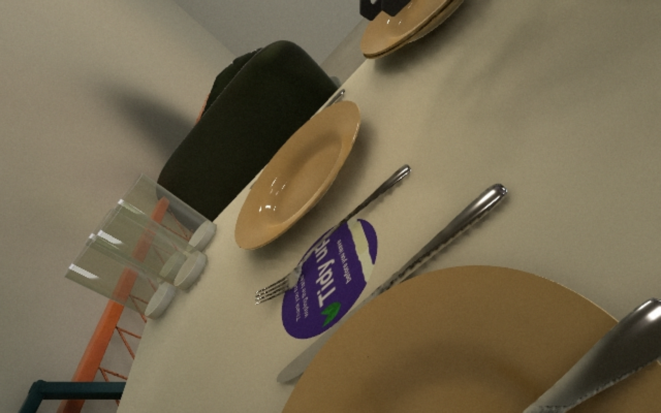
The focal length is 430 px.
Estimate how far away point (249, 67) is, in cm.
129.2
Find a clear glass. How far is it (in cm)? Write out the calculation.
Location: (154, 249)
Edges: (107, 220), (197, 280)
Apparent span = √((197 - 107)² + (280 - 220)²) = 108 px
Actual span ≈ 16.1 cm
Depth = focal length × actual span / apparent span = 430 × 16.1 / 108 = 64.1 cm
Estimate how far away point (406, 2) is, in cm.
39.4
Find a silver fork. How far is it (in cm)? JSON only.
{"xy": [295, 274], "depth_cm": 42.7}
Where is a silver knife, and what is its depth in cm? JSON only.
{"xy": [483, 204], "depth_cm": 28.5}
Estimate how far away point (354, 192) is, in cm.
44.3
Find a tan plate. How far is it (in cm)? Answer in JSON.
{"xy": [273, 213], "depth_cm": 56.6}
